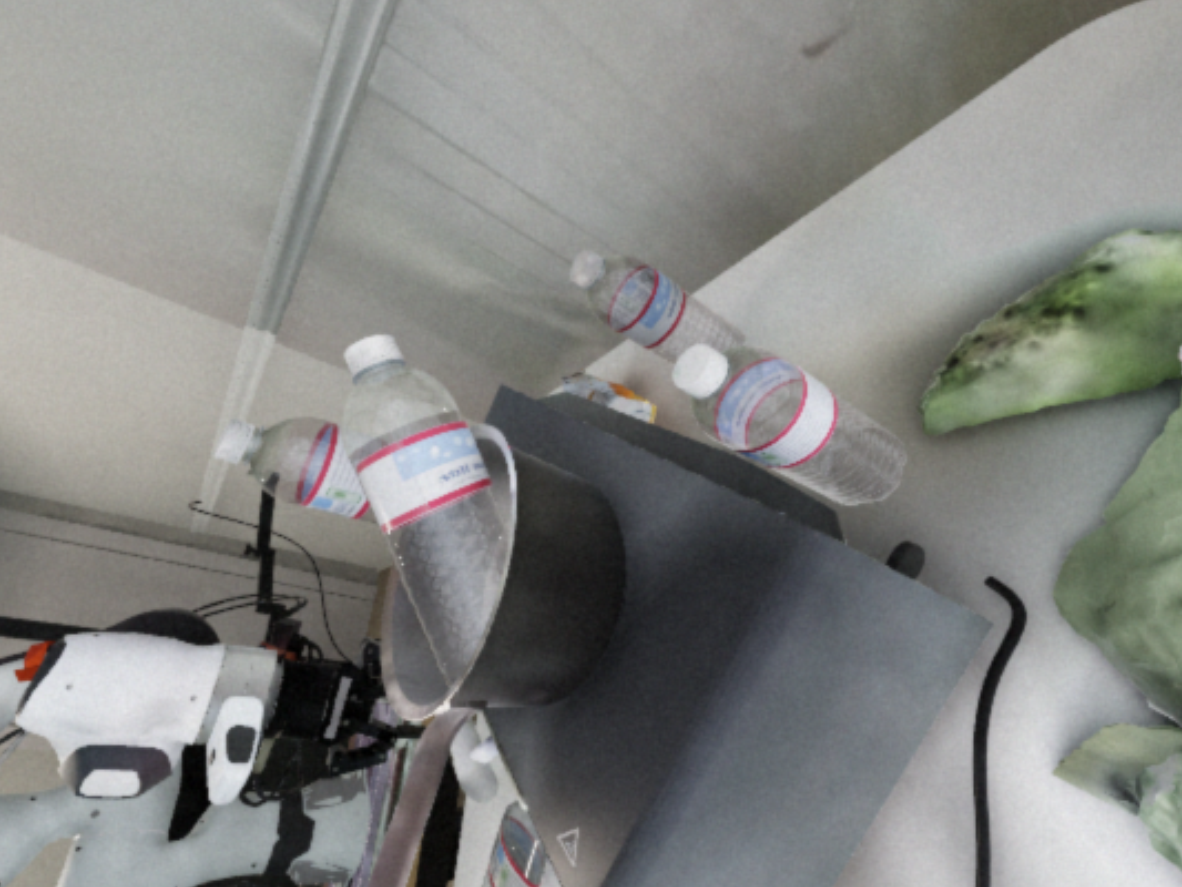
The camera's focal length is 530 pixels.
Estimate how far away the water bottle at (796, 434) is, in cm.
32.4
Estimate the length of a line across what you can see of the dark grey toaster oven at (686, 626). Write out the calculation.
Real size: about 23.0 cm
Edges: (561, 885), (763, 470)
Apparent size = sqrt((763 - 561)^2 + (885 - 470)^2) = 462 px
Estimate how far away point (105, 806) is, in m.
0.724
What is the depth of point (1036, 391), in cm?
30.6
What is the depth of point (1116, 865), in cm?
24.3
